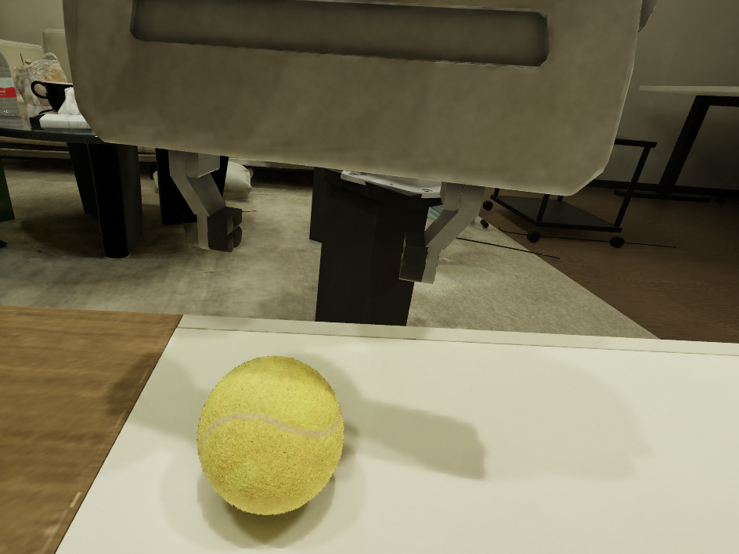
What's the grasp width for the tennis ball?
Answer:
The span of the tennis ball from edge to edge is 6.1 cm.
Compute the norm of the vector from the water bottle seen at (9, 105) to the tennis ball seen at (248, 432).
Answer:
The water bottle seen at (9, 105) and the tennis ball seen at (248, 432) sit about 147.6 cm from each other.
